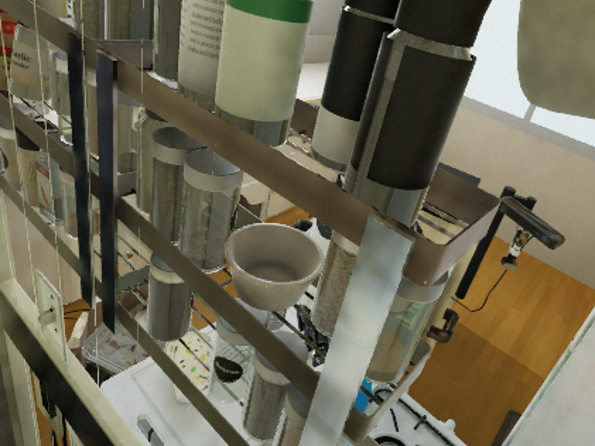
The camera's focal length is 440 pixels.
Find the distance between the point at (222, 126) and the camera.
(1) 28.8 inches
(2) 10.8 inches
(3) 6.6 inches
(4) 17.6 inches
(2) 10.8 inches
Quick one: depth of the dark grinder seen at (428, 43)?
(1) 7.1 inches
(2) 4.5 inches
(1) 7.1 inches
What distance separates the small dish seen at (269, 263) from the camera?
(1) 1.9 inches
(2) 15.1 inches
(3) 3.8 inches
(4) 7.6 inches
(2) 15.1 inches
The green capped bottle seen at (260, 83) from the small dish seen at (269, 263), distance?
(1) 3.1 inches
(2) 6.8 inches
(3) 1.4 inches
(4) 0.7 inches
(2) 6.8 inches
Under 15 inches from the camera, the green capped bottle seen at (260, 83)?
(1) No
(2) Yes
(2) Yes
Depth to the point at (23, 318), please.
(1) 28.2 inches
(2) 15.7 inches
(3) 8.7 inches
(1) 28.2 inches
